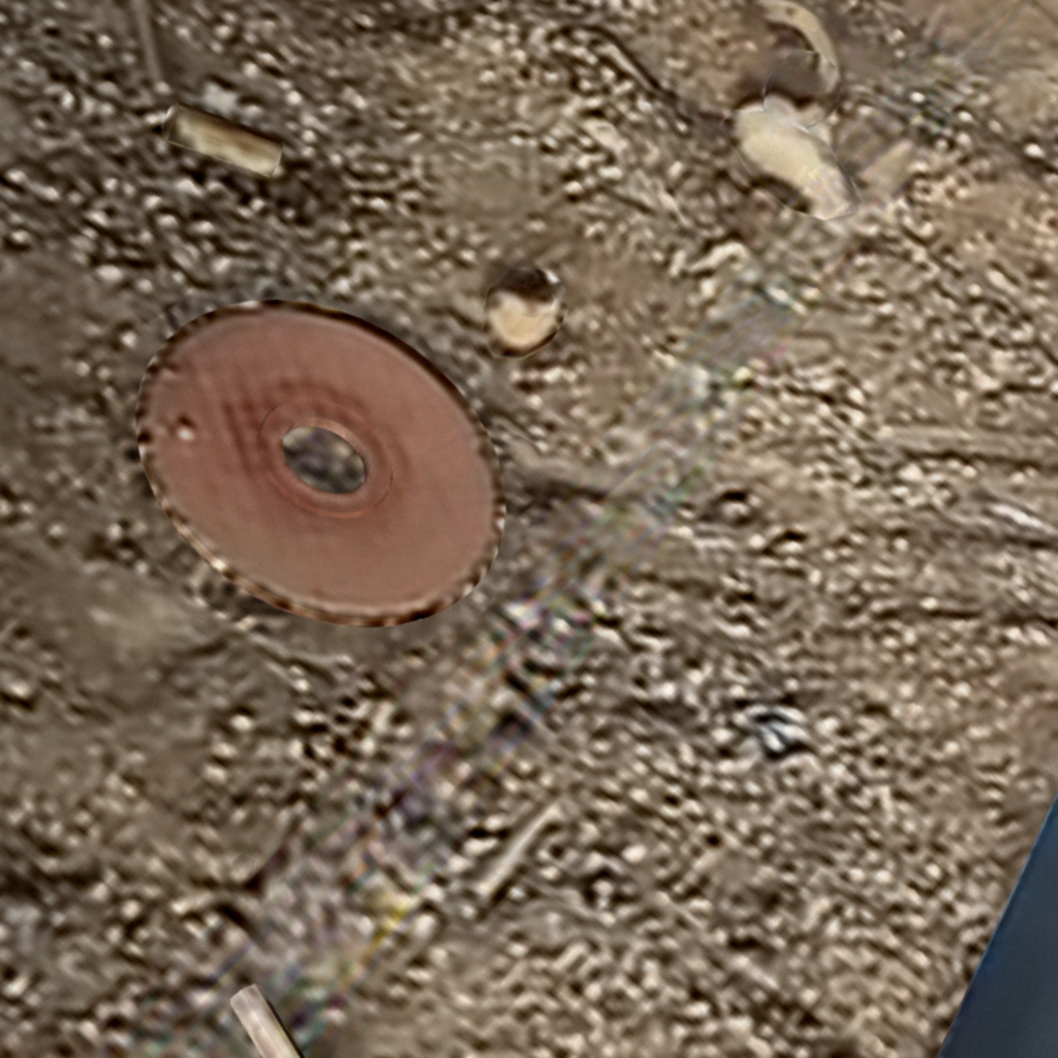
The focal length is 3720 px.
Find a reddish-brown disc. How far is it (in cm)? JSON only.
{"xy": [312, 558], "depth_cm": 62.3}
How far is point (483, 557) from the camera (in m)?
0.639
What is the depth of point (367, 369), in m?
0.653
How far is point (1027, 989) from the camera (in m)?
0.610
